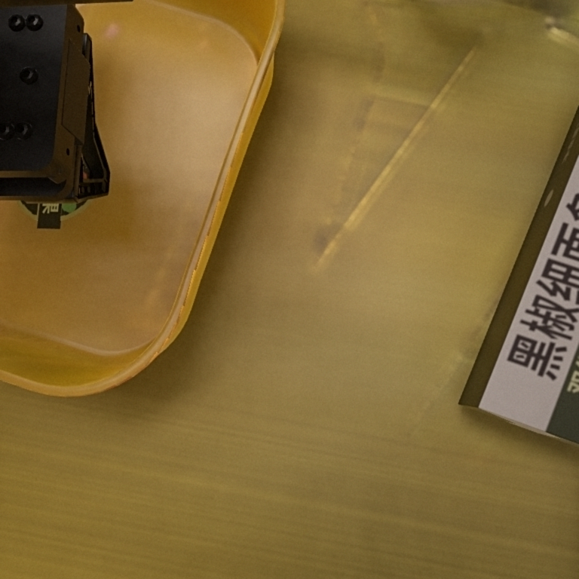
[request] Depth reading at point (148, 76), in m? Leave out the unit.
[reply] 0.316
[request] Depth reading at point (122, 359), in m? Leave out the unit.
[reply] 0.293
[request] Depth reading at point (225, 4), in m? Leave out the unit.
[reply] 0.312
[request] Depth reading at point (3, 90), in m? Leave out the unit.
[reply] 0.184
